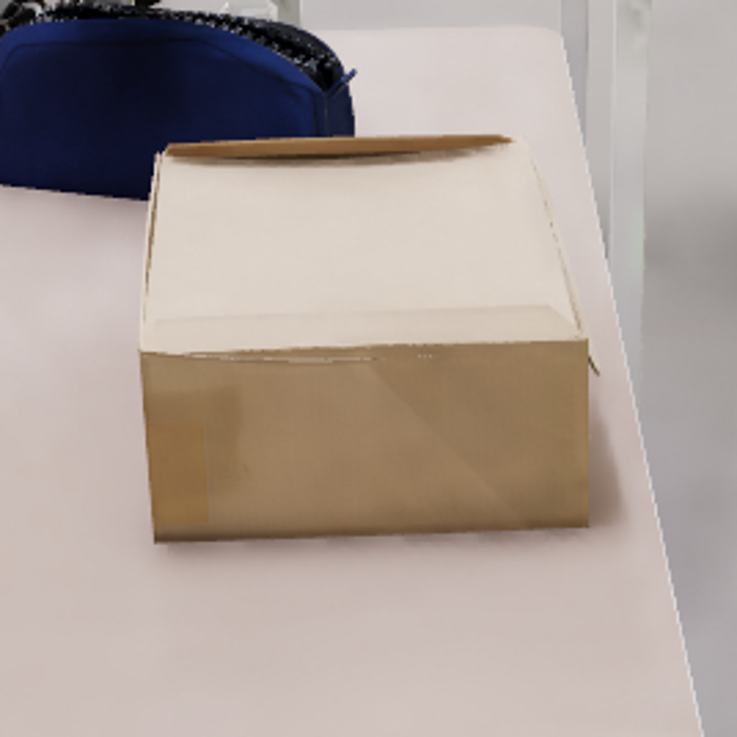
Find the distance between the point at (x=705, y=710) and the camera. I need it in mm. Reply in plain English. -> By my estimate, the point at (x=705, y=710) is 2568 mm from the camera.
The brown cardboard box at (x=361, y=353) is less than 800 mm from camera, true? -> nope
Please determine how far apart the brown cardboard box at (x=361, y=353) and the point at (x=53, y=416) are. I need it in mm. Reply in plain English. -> The Euclidean distance from the brown cardboard box at (x=361, y=353) to the point at (x=53, y=416) measures 210 mm.
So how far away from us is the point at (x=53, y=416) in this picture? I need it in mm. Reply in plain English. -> The range from the camera to the point at (x=53, y=416) is 1185 mm.
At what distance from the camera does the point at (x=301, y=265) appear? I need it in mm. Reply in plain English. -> Looking through the camera, the point at (x=301, y=265) is about 1128 mm away.
